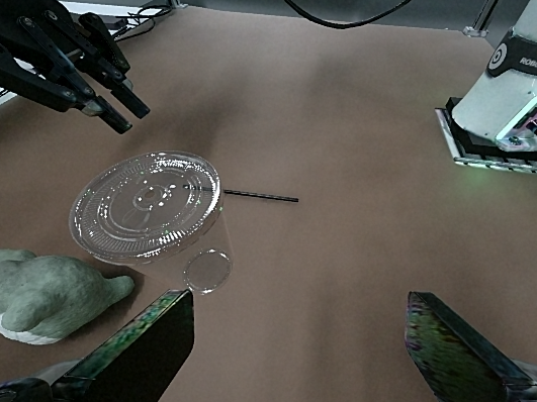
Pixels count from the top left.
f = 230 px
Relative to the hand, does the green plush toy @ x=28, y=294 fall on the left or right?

left

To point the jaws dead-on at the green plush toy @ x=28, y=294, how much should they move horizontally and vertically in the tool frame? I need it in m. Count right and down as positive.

(-0.222, 0.043)

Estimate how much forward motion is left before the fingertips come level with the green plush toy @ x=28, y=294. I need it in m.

0.093

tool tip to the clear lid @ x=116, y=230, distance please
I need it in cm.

13.8

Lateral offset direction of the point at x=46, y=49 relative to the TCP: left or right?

left

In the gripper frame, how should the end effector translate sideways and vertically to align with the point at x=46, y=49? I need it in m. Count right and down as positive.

(-0.233, -0.166)

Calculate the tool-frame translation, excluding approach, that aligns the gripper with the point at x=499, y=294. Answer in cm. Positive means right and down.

(24.0, 8.8)

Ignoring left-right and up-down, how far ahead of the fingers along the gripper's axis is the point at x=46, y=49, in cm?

14.6

